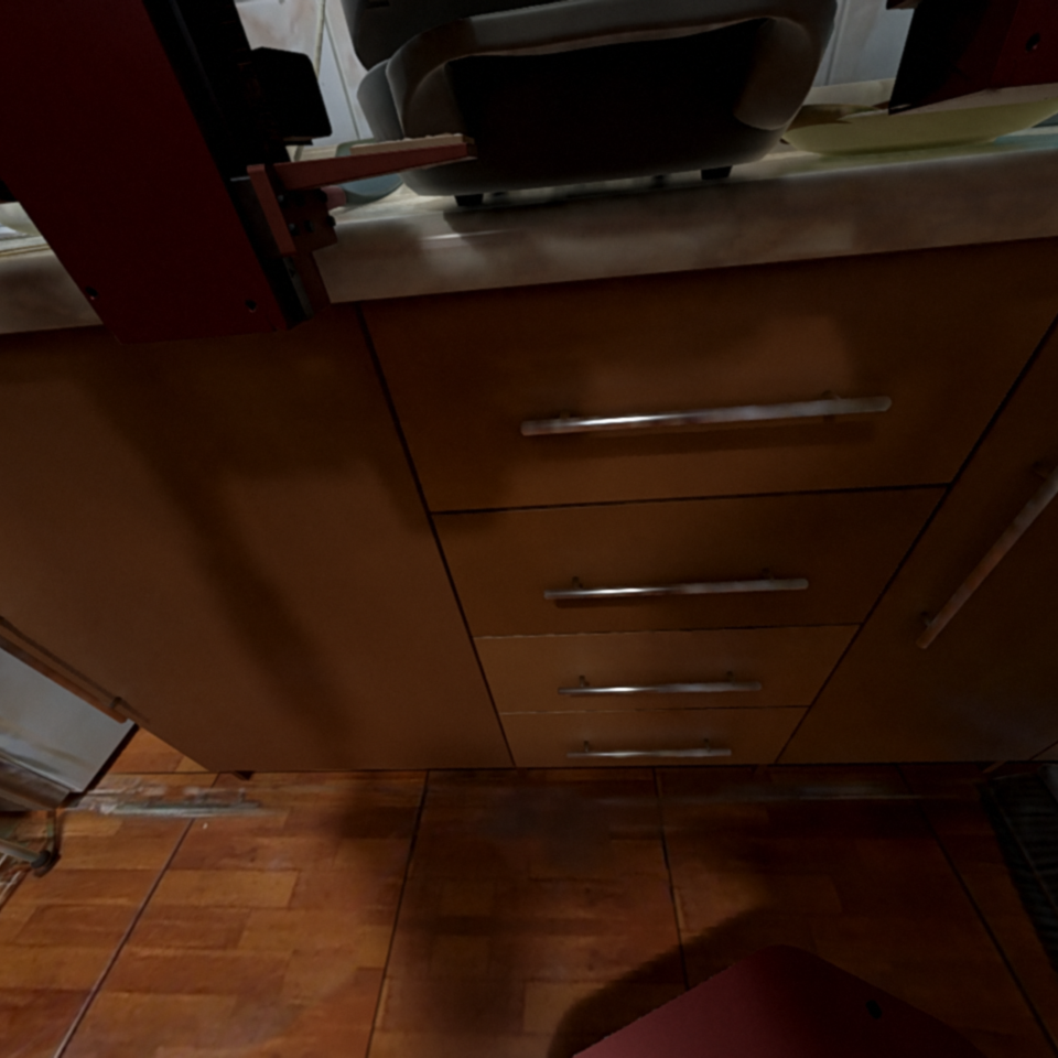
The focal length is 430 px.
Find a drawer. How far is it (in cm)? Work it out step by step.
Location: (538, 574)
Edge pixels: (452, 577), (905, 552)
Apparent size = √((905 − 452)² + (577 − 552)²) = 454 px
True size ≈ 44.4 cm
Distance from the camera = focal length × true size / apparent size = 430 × 44.4 / 454 = 42.1 cm
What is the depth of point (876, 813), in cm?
75.8
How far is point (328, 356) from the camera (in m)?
0.299
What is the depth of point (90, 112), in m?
0.131
